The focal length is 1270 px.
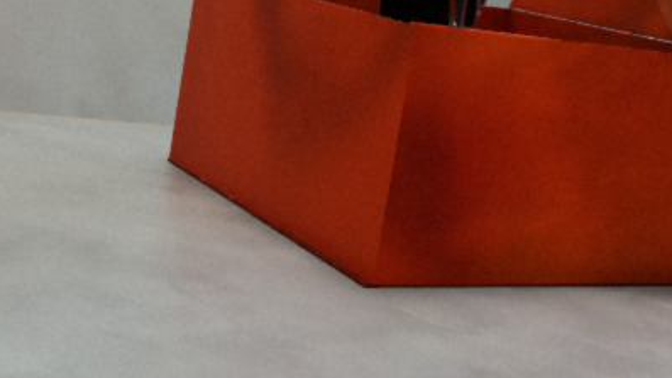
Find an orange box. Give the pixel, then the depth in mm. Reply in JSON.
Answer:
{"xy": [449, 165], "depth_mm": 478}

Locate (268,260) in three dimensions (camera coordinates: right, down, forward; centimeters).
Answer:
(-2.6, 2.8, 49.5)

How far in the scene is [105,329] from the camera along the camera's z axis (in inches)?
15.19

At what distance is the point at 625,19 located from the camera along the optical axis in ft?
2.13

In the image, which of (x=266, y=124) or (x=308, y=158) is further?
(x=266, y=124)

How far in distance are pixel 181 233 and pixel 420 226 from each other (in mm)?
102

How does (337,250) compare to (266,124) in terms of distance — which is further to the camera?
(266,124)

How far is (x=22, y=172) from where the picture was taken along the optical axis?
22.89 inches

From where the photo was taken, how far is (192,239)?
1.667 feet

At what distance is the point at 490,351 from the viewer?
423mm

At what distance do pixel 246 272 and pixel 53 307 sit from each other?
94 mm

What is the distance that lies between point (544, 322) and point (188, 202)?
183 millimetres

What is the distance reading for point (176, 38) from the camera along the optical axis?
2168 mm

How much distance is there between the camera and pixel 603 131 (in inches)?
20.08

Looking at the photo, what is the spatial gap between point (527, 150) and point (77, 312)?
0.19m

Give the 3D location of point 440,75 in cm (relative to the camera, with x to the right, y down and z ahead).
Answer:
(3.8, -4.2, 46.6)

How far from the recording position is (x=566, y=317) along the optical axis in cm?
47.9
